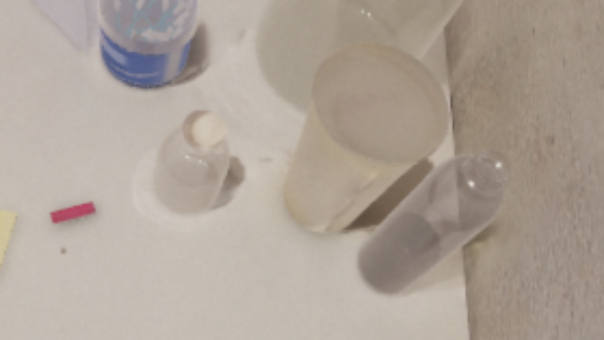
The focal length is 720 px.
the grey water bottle @ (457, 198) width = 0.052 m
the tall frosted container width (real) = 0.092 m
the tall frosted container distance from viewpoint = 0.516 m
measured depth of the grey water bottle @ (457, 198) = 0.472 m
